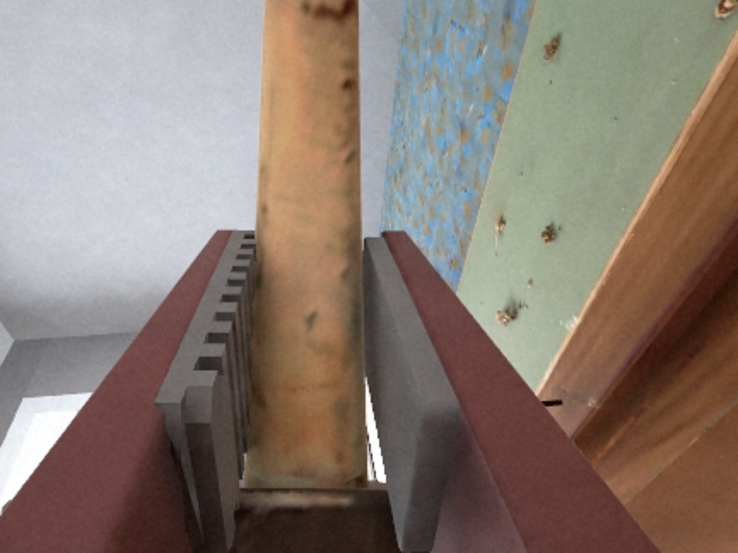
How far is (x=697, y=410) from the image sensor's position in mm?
81

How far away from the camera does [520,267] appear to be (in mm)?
912

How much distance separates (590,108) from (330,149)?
744 millimetres

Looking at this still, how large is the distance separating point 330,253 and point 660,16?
68.7cm

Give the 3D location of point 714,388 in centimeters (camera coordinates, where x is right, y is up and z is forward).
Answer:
(5.5, -1.8, 7.8)

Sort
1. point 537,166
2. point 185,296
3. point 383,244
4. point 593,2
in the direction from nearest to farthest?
1. point 185,296
2. point 383,244
3. point 593,2
4. point 537,166

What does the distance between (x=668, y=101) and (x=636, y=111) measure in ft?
0.16

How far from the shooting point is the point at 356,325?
61mm

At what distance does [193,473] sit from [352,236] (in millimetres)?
40

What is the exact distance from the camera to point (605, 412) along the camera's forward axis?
0.10 m

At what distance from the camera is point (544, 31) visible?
0.81 meters

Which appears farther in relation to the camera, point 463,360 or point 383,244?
point 383,244

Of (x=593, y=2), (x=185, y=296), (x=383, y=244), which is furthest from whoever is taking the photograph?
(x=593, y=2)

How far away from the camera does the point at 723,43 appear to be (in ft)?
1.67

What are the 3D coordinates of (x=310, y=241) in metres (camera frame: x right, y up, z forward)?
(-0.009, 0.005, 0.063)

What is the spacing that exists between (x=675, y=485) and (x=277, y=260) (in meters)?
0.09

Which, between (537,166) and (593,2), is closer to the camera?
(593,2)

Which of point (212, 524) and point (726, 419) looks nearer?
point (212, 524)

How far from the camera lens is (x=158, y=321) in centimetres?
4.2

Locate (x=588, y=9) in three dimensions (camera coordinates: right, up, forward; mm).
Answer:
(305, 379, 699)

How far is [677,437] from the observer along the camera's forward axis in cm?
8.5

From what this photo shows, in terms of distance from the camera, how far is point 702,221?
70mm
